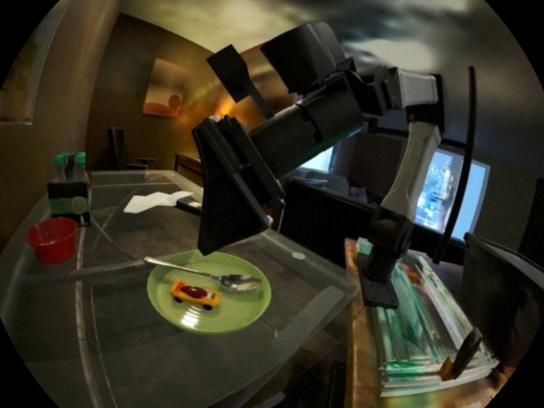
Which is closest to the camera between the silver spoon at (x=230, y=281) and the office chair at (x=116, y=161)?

The silver spoon

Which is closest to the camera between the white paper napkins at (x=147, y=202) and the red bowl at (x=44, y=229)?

The red bowl

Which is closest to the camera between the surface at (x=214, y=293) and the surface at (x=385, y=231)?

The surface at (x=214, y=293)

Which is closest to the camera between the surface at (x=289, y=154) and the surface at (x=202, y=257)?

The surface at (x=289, y=154)

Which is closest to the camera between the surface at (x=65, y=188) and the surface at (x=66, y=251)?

The surface at (x=66, y=251)

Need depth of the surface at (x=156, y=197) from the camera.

Approx. 635mm

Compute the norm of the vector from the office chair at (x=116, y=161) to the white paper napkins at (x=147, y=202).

Approx. 1488mm

